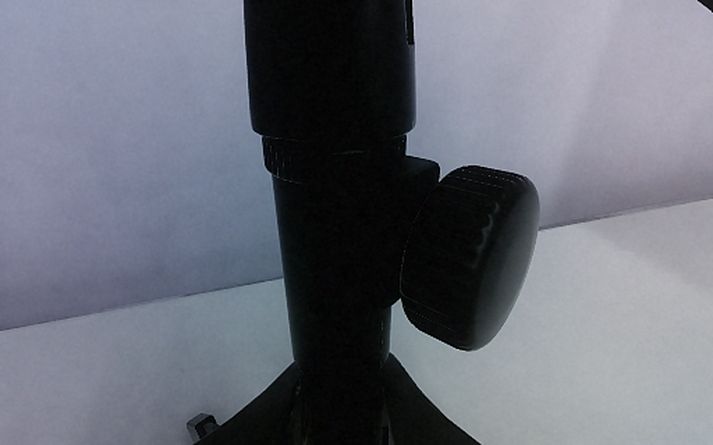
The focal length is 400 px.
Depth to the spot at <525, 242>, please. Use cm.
About 4.6 centimeters from the camera.
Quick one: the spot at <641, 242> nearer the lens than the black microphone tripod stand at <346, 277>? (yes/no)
No.
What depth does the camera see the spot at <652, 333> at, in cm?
25.5 centimeters from the camera.
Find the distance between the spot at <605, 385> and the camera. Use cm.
Roughly 21.9 centimeters from the viewpoint.
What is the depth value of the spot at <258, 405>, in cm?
It's about 6.2 centimeters away.
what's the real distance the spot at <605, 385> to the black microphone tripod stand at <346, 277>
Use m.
~0.228 meters
